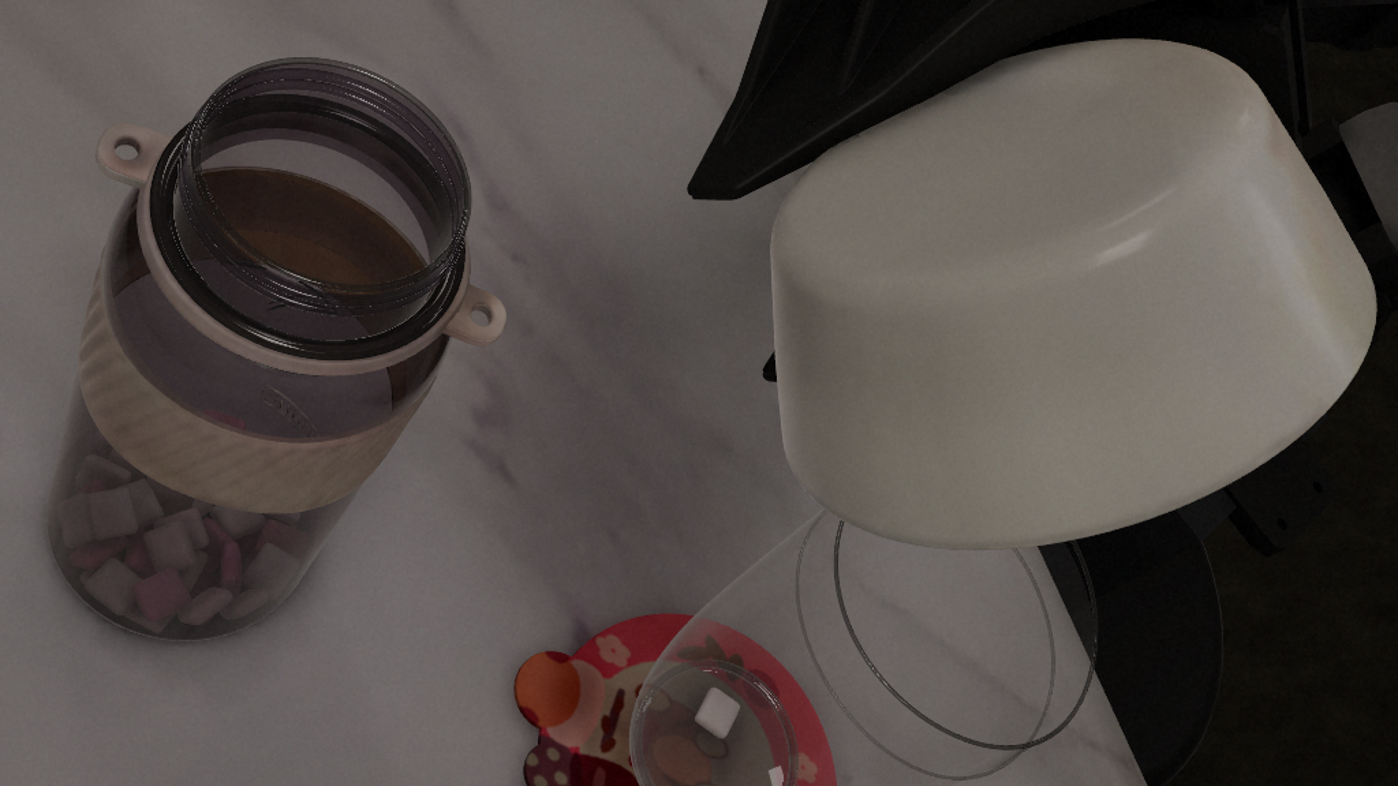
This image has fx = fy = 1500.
Let's figure out how wide the small white bowl seen at 1135,244 is. Report lengths in millimetres. Return JSON. Answer: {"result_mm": 107}
Let's figure out how wide the bottle seen at 264,225 is. Report lengths in millimetres. Return JSON. Answer: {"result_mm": 85}
How far is the bottle seen at 264,225 to the small white bowl seen at 1135,244, in millimetres? Return JSON. Answer: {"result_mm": 248}
Which is the more distant of the bottle seen at 264,225 and the small white bowl seen at 1135,244? Return JSON. Answer: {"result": "bottle"}
